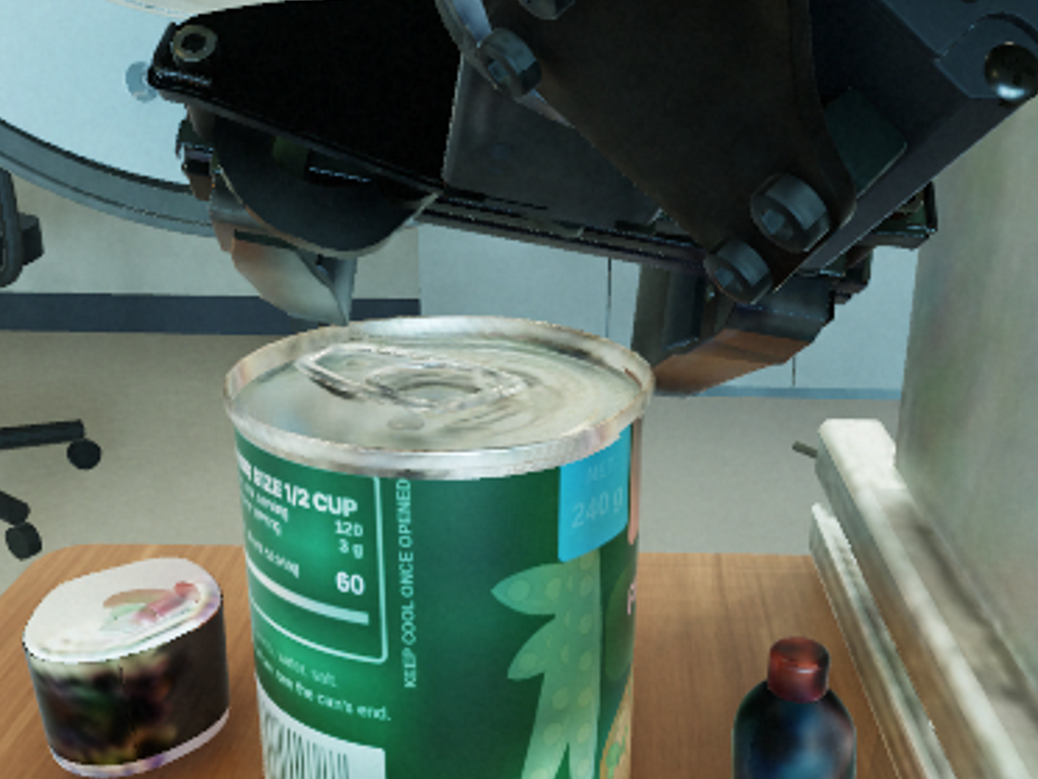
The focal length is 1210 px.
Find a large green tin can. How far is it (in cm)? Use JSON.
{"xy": [464, 654], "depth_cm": 17.3}
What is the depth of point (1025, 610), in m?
0.187
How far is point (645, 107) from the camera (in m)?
0.086
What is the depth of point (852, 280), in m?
0.174
